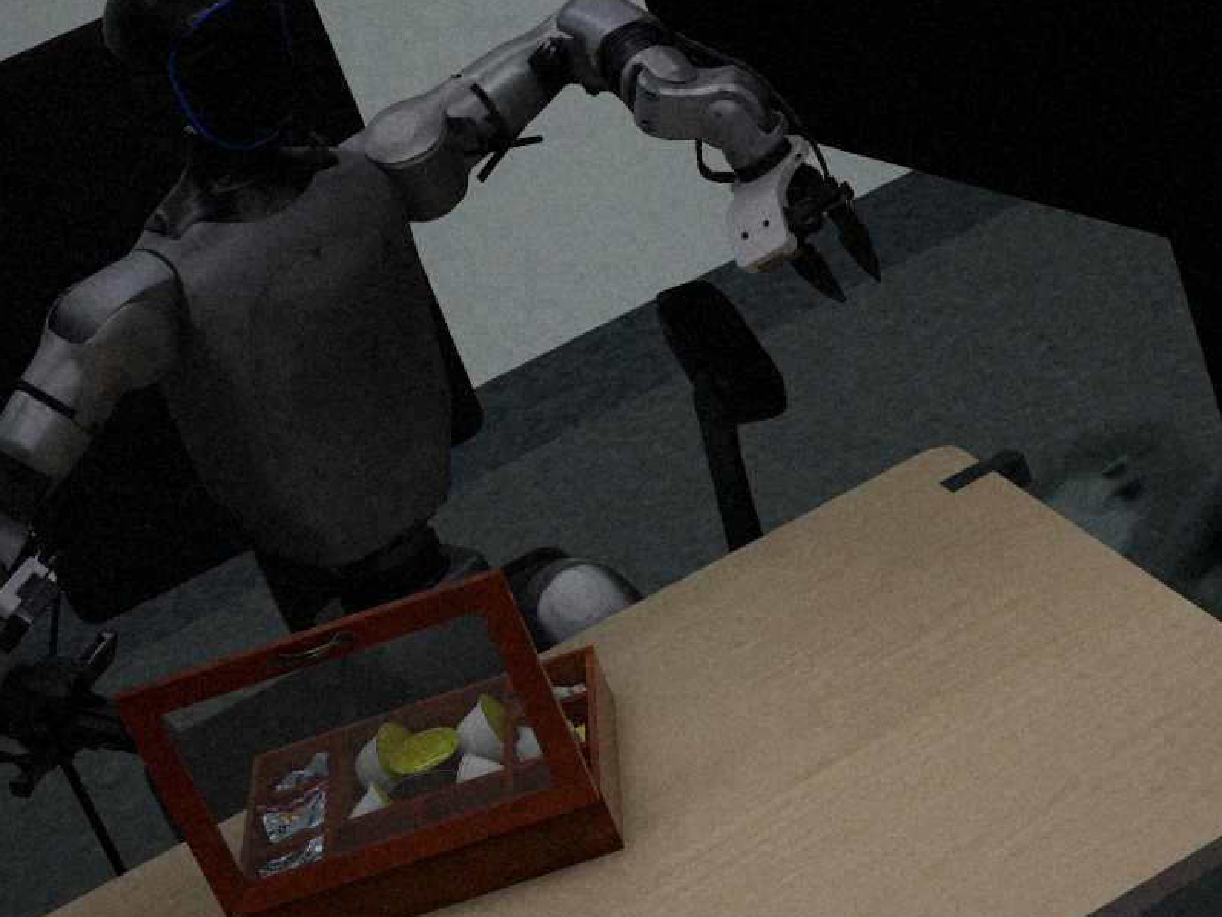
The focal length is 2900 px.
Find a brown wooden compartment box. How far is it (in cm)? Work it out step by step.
Pixel: (476, 756)
Opposite edges: (181, 832), (610, 691)
Size in pixels = √((610 − 181)² + (832 − 691)²) = 452 px
True size ≈ 32.2 cm
Depth = focal length × true size / size in pixels = 2900 × 32.2 / 452 = 206.6 cm
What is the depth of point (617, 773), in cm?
202.1
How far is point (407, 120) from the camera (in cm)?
226.4
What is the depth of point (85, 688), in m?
1.901
